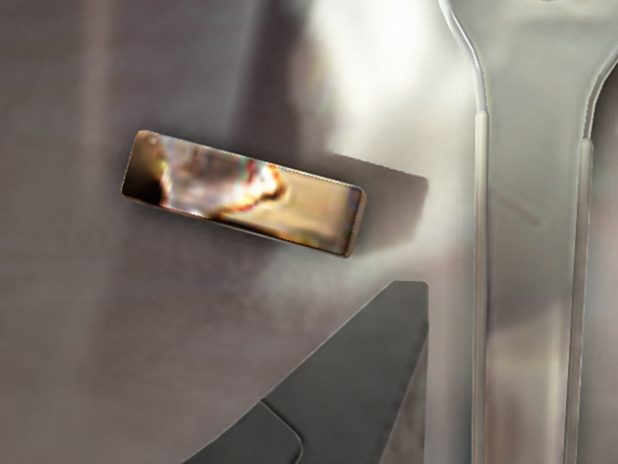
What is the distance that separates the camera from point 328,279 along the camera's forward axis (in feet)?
0.423

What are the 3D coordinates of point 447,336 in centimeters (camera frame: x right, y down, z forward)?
(1.8, 1.3, 12.6)

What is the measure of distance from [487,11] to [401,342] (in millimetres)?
55

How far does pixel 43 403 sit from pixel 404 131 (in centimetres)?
6.0

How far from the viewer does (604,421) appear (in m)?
0.122

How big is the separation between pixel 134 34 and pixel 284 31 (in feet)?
0.067

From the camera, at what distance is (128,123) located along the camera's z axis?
135mm

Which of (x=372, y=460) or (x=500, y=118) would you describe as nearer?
(x=372, y=460)

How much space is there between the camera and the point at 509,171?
122mm

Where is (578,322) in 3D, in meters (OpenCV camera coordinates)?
(0.033, 0.011, 0.119)

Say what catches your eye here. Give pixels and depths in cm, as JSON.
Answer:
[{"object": "silver wrench", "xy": [540, 279], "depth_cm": 12.1}, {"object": "small rectangular block", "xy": [339, 210], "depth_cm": 12.2}]

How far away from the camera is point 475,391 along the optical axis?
12.0 cm

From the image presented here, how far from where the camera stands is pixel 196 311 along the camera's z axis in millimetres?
131

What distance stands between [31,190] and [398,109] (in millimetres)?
51

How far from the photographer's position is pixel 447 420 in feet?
0.410

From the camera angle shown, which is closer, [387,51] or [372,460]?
[372,460]

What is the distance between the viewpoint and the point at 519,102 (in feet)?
0.403
